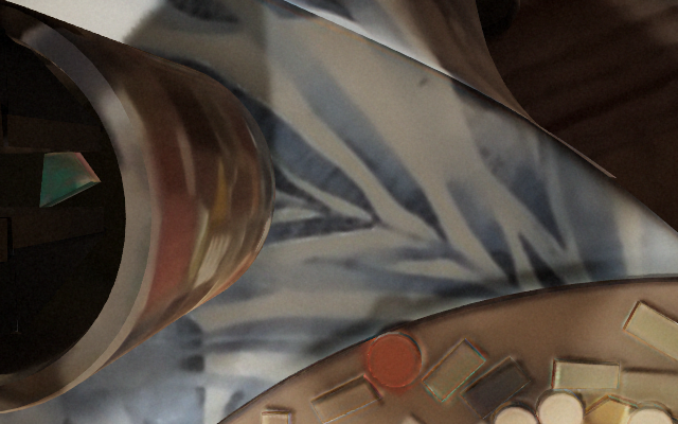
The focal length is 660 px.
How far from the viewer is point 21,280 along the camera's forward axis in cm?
12.8

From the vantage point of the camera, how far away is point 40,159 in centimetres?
21.0

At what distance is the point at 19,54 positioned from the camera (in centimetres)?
12.7

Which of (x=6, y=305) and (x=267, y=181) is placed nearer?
(x=6, y=305)

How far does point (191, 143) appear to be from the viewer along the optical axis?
14.3cm

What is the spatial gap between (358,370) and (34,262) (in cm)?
10.9

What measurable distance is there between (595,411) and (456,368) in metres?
0.04

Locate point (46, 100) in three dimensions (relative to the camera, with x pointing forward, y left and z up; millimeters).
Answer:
(136, 61, 23)

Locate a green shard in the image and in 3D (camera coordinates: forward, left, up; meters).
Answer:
(72,166), at (0.157, 0.064, 0.011)

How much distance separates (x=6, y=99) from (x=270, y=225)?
0.323 ft

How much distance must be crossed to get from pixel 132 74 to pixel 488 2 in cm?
64.9

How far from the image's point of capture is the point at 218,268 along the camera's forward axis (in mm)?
168

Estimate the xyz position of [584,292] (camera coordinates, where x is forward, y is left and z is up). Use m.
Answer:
(0.198, -0.074, -0.024)

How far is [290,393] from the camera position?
0.695 ft

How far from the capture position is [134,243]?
0.12 metres

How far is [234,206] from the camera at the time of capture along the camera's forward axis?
0.549ft

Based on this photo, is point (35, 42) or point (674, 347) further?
point (674, 347)
